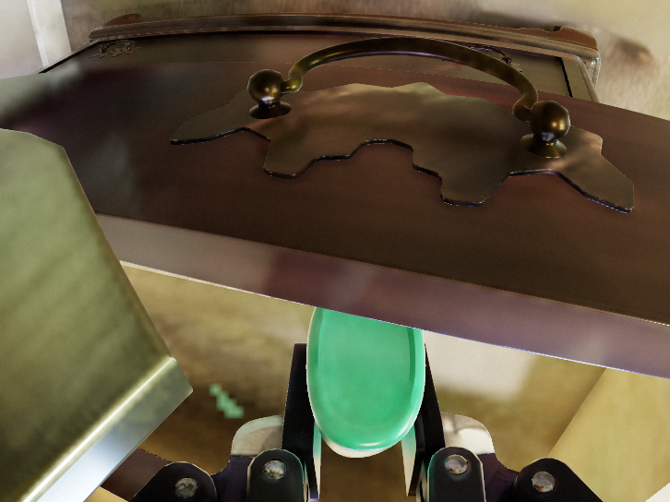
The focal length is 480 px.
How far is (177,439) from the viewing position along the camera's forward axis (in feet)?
1.201

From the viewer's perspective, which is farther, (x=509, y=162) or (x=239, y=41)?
(x=239, y=41)

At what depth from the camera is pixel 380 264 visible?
6.7cm

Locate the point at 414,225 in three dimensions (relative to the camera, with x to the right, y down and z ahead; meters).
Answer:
(0.012, -0.004, 0.074)

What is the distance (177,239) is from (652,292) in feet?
0.251

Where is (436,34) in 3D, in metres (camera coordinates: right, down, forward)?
(0.140, -0.302, 0.611)

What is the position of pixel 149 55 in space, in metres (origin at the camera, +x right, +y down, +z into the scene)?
(-0.274, -0.292, 0.638)

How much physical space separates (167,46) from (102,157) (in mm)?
675

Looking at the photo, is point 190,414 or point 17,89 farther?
point 190,414

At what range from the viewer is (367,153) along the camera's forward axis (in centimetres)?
9.3

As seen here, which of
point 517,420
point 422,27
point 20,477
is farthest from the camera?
point 422,27

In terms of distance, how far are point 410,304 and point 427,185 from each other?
0.079 feet

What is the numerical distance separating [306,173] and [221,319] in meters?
0.151

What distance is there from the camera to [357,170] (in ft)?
0.288

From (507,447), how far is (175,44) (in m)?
0.705

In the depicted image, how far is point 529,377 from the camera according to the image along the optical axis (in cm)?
17.8

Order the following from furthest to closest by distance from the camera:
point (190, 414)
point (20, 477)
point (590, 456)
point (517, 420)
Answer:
point (190, 414)
point (517, 420)
point (590, 456)
point (20, 477)

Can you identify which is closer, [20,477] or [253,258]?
[20,477]

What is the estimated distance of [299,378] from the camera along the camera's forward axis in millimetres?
117

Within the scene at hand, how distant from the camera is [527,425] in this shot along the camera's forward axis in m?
0.198

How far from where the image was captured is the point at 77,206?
5.3 centimetres

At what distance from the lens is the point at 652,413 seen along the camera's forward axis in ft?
0.364

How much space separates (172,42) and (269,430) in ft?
2.403
